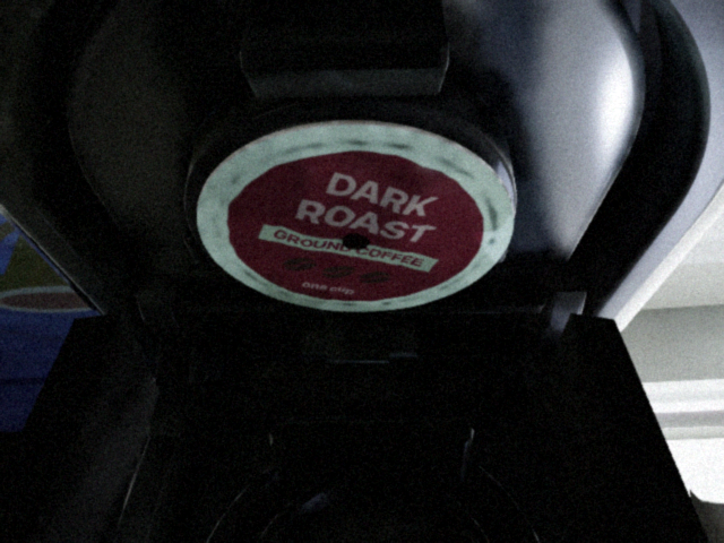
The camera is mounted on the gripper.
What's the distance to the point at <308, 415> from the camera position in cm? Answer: Roughly 14.5 cm from the viewpoint.
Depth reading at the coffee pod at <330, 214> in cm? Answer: Somewhere near 8.5 cm.
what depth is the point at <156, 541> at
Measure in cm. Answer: 11.6 cm from the camera.
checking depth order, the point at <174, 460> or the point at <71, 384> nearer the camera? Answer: the point at <71, 384>
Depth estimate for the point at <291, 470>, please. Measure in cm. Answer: I'd say 12.4 cm.
